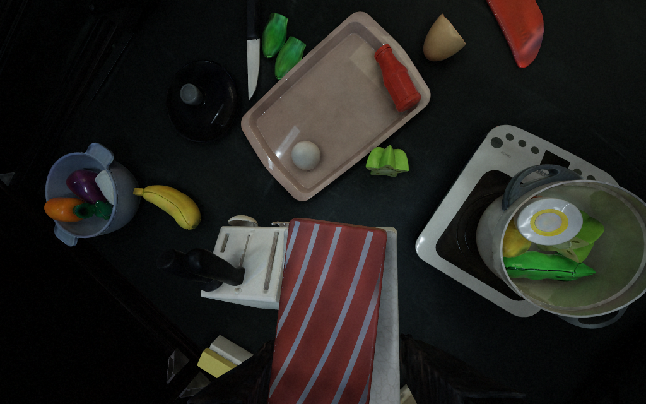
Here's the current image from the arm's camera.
[request] if the hand moves 400mm straight ahead, does it still fall short of the black pot lid located at (213, 95)
a. No
b. Yes
[reply] a. No
[request] The red toy ketchup bottle located at (399, 80) closer than 140mm to the fingertips?
a. Yes
b. No
[reply] b. No
[request] The black pot lid located at (213, 95) is on the left or the right of the end effector?
a. left
b. right
[reply] a. left
[request] In the wrist cam view, is the black pot lid located at (213, 95) up or down from where the gripper points, and by how much?
a. 154mm down
b. 154mm up
[reply] b. 154mm up
